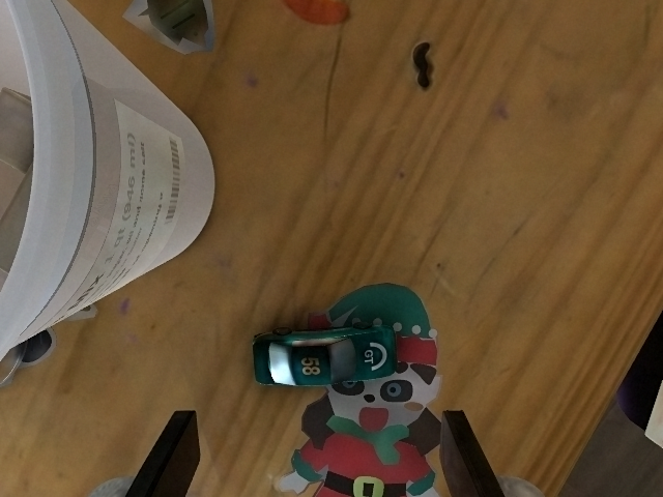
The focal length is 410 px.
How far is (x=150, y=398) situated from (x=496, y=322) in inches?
7.13

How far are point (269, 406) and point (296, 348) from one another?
0.045 m

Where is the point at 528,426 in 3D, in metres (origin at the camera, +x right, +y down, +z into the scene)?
(0.103, 0.092, 0.211)

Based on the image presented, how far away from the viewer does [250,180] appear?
19.8 cm

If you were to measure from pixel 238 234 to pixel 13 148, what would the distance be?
0.094 meters

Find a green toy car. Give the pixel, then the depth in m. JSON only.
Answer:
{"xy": [330, 358], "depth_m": 0.186}

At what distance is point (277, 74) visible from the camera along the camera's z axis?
193 millimetres

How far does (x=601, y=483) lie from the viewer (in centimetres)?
121.7

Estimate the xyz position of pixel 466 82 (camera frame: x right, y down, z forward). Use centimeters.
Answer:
(6.5, -8.0, 19.4)

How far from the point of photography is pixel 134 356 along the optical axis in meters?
0.206

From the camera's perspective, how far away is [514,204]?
0.200 m

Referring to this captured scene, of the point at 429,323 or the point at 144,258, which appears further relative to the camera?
the point at 429,323

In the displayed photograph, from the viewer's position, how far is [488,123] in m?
0.196

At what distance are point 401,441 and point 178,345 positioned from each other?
0.411 ft

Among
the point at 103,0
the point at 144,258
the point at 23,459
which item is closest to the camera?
the point at 144,258

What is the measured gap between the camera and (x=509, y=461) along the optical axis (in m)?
0.213

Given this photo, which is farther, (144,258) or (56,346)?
(56,346)

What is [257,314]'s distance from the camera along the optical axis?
20.5 centimetres
